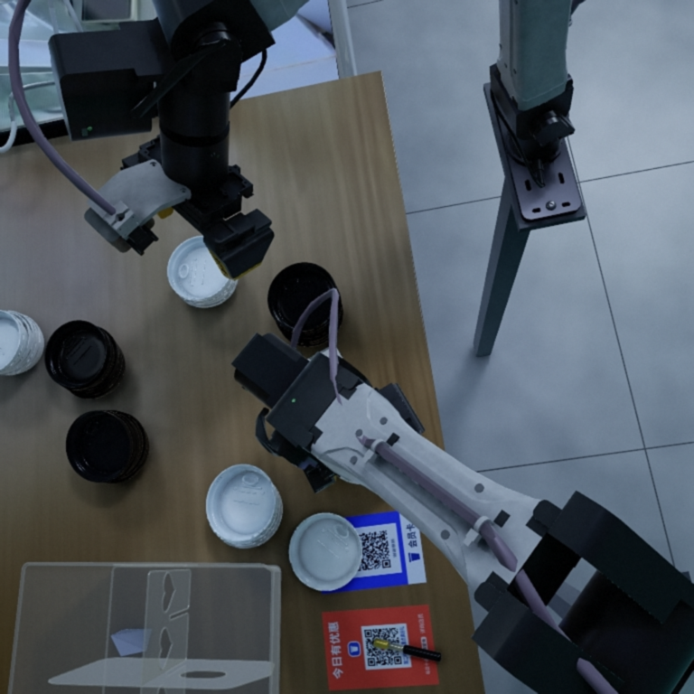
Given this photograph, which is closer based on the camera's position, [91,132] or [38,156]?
[91,132]

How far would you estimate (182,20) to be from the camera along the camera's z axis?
0.40 metres

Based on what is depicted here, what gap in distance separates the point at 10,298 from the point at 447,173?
1.43 metres

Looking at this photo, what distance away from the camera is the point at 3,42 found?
2.910 ft

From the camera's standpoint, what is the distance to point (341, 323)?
76.5 cm

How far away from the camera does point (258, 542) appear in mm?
710

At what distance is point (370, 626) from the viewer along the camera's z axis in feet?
2.28

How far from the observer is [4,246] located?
0.88 meters

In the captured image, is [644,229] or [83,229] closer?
[83,229]

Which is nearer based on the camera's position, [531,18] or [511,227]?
[531,18]

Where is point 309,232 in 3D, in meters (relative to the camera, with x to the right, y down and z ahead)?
(-0.049, -0.148, 0.821)

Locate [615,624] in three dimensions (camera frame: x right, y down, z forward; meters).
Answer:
(0.141, 0.146, 0.333)

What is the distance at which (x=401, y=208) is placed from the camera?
0.81m

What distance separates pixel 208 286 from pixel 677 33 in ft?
6.28

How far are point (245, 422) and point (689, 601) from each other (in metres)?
0.54

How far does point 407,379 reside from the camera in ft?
2.48

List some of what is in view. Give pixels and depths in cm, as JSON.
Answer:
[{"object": "white lid", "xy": [253, 508], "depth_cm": 70.4}, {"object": "black lid", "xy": [86, 362], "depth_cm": 77.8}]

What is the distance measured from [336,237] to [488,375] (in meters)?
1.09
